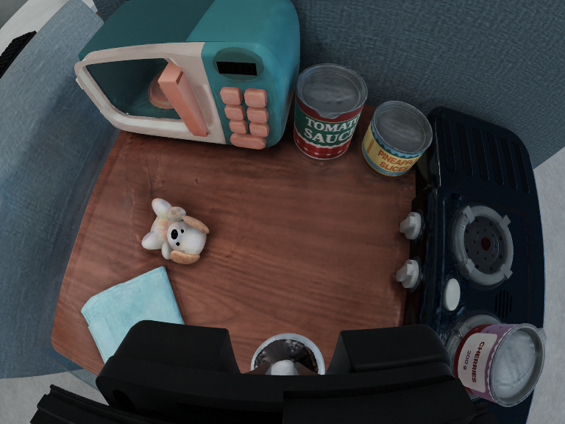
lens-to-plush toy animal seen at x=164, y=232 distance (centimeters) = 25.4
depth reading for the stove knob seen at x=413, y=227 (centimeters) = 24.9
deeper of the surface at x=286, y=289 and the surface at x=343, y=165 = surface at x=343, y=165
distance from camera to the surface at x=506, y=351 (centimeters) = 14.6
